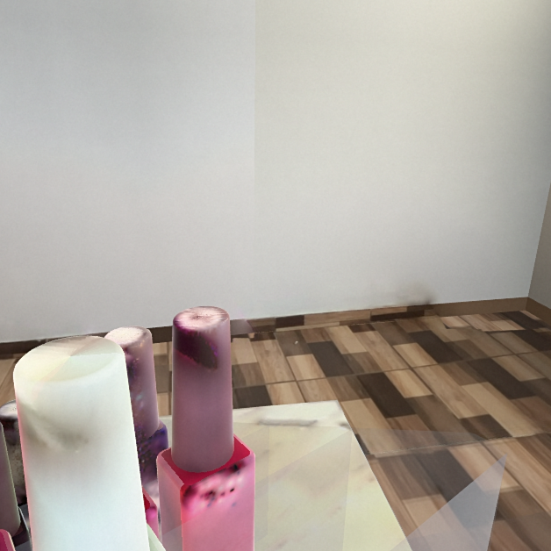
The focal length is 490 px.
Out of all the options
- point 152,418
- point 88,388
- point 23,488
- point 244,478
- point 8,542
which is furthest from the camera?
point 23,488

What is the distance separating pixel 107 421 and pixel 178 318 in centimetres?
6.0

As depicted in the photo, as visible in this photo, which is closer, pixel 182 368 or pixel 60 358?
pixel 60 358

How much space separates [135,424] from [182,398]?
0.049m

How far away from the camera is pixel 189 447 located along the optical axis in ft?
0.450

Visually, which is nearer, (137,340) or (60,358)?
(60,358)

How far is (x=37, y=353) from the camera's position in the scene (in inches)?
2.91

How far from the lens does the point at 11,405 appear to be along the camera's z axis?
0.639 feet

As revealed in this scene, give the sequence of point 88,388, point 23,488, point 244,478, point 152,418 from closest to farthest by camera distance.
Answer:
1. point 88,388
2. point 244,478
3. point 152,418
4. point 23,488

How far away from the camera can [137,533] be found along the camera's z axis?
82 mm

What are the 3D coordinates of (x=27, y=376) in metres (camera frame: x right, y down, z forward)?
(-0.034, 0.014, 0.068)

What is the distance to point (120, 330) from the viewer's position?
171 mm

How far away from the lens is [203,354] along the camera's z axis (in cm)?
12.8

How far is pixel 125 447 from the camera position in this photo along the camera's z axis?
2.98 inches

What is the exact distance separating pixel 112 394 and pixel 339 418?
313 mm

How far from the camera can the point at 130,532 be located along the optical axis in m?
0.080

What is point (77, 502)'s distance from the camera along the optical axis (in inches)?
2.84

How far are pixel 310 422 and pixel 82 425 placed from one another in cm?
30.6

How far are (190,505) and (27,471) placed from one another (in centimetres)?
7.3

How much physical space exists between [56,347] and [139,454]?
0.373ft

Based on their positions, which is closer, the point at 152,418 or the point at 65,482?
the point at 65,482

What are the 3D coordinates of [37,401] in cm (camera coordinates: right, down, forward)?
(-3.2, 1.7, 6.7)

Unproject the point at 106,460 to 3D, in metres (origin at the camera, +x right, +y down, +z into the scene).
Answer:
(-0.025, 0.027, 0.073)
